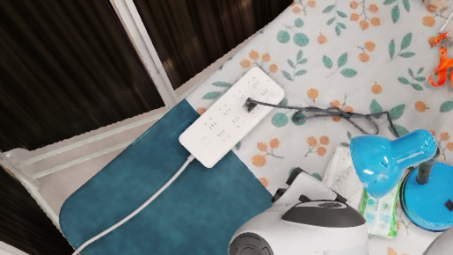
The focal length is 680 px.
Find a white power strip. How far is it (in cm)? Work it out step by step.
Pixel: (200, 134)
Endpoints: (187, 159), (271, 79)
Size in pixels = sqrt((271 - 187)^2 + (159 - 79)^2) = 116 px
Actual size: about 24.3 cm
Depth = focal length * actual size / size in pixels = 680 * 24.3 / 116 = 142.4 cm
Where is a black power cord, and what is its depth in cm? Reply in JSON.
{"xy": [360, 115], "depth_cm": 140.8}
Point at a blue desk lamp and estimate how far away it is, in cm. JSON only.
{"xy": [377, 163], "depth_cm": 114.0}
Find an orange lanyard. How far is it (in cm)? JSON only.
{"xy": [447, 64], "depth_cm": 145.2}
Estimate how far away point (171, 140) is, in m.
1.424
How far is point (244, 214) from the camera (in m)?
1.382
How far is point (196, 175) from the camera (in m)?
1.404
